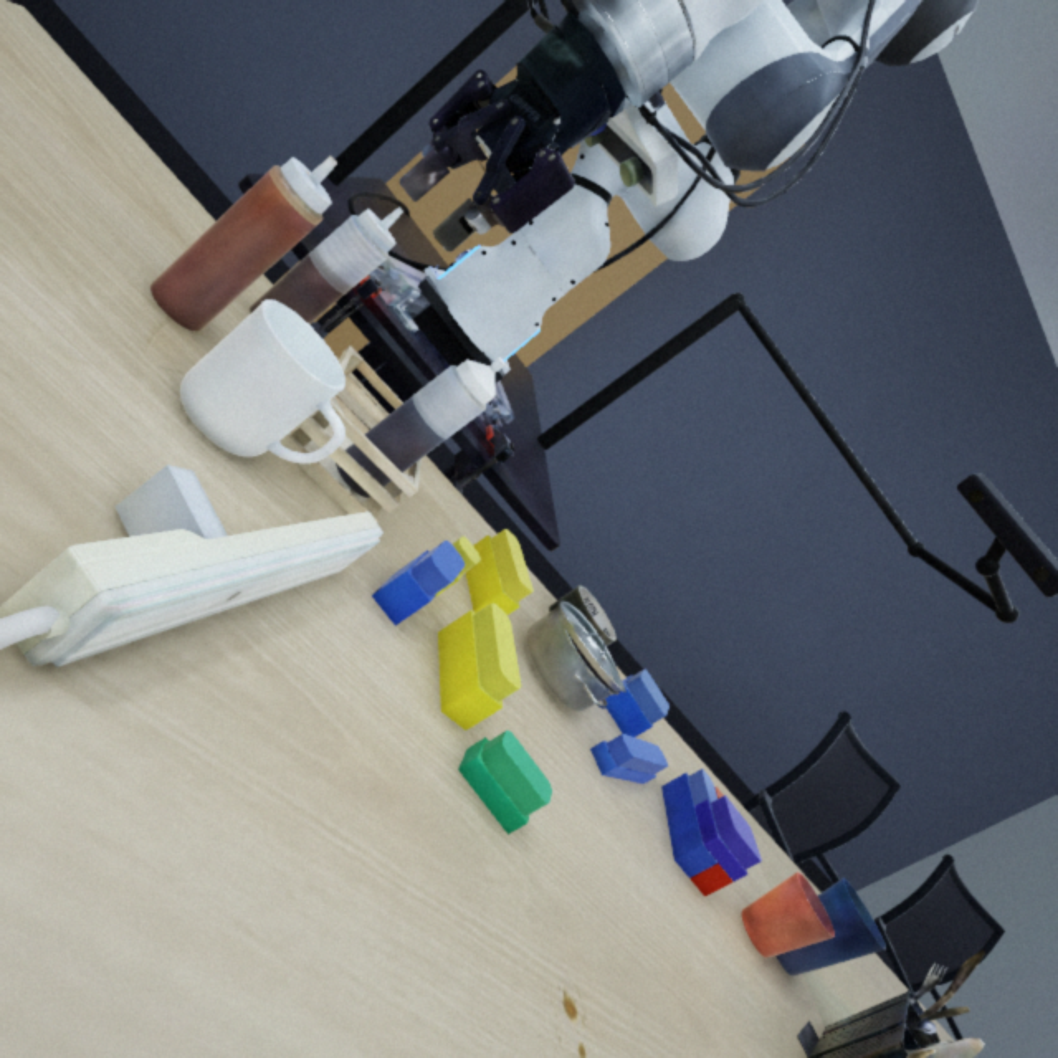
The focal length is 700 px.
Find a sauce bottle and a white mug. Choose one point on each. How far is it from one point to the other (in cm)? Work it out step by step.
Sauce bottle: pixel (422, 432), depth ≈ 61.4 cm
White mug: pixel (262, 409), depth ≈ 48.5 cm
Offset across the image ≈ 9.1 cm
Depth offset = 61.4 − 48.5 = 12.9 cm
Distance = √(offset across the image² + depth offset²) = √(9.1² + 12.9²) = 15.8 cm
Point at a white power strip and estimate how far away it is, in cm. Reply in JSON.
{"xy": [121, 600], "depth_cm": 28.3}
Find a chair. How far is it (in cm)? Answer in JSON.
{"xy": [842, 734], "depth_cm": 206.1}
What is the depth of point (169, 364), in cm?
51.2
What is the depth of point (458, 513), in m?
0.867
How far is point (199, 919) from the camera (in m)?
0.285
